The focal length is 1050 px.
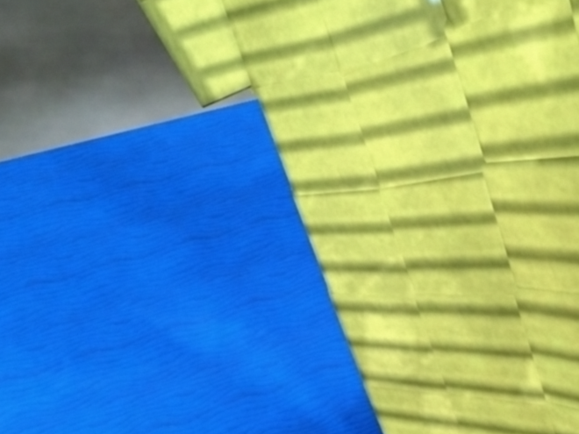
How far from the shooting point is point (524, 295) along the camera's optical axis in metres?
0.542

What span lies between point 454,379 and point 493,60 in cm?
21.1

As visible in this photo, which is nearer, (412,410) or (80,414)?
(412,410)

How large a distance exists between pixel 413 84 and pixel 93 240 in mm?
392

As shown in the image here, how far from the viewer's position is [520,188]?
0.509m

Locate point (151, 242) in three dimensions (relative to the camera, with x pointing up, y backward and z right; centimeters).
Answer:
(-2.1, -85.2, -11.1)

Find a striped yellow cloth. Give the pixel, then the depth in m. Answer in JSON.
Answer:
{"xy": [525, 242], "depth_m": 0.523}

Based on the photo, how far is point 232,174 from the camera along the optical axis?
0.921 meters

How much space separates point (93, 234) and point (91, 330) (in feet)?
0.333

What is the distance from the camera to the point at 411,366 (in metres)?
0.639

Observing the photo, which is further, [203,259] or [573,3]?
[203,259]

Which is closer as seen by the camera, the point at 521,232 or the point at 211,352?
the point at 521,232

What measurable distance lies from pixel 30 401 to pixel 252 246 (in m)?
0.220

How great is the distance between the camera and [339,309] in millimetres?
663

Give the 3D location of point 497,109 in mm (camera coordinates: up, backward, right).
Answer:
(52, -500, 100)

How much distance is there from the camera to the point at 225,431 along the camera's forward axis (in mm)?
725

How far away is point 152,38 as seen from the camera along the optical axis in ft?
4.032

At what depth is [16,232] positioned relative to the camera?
84.8cm
